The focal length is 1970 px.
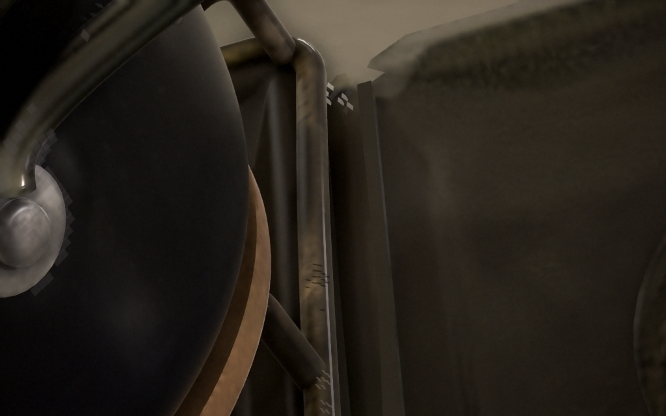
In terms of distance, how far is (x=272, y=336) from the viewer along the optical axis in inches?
14.23

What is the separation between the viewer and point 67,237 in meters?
0.274

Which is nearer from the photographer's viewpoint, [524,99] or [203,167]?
[203,167]

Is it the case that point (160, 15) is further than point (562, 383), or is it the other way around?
point (562, 383)

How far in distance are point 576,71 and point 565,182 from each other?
0.109 feet

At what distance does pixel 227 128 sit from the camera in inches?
12.48

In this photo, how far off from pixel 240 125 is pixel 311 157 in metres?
0.091

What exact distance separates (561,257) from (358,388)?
0.057 metres

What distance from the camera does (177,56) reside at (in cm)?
30.1

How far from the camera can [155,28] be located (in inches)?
9.94

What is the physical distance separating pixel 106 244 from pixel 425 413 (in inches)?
4.66

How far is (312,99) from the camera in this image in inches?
17.13

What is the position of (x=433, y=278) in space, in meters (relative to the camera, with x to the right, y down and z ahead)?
(0.021, 0.015, 0.414)

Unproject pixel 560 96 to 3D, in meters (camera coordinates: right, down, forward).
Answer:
(0.052, -0.025, 0.448)

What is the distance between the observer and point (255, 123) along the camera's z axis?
0.448 metres

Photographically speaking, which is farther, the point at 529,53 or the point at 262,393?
the point at 529,53

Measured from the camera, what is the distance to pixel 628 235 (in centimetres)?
41.1

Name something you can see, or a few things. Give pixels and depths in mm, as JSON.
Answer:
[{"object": "stove grate", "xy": [272, 42], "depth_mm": 446}]
